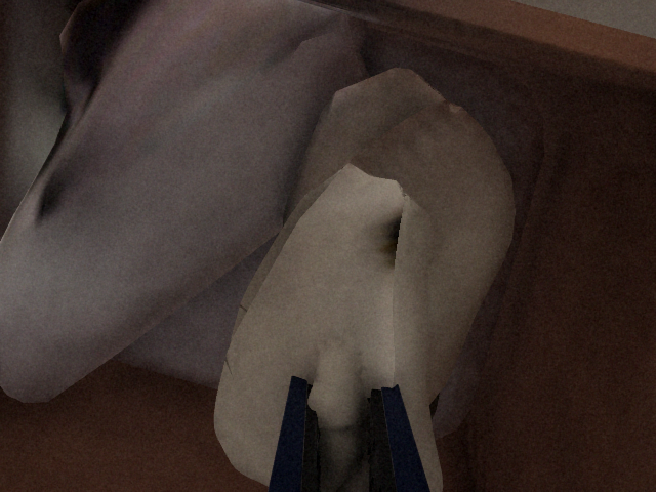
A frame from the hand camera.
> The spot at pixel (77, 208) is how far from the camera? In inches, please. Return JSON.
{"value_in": 8}
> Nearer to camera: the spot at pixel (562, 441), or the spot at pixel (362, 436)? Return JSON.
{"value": "spot at pixel (362, 436)"}
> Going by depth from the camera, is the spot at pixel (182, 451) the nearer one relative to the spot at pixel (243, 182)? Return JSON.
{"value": false}
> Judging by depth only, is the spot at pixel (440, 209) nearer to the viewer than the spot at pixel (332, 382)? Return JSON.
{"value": false}
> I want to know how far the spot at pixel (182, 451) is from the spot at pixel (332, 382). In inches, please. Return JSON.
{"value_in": 7}
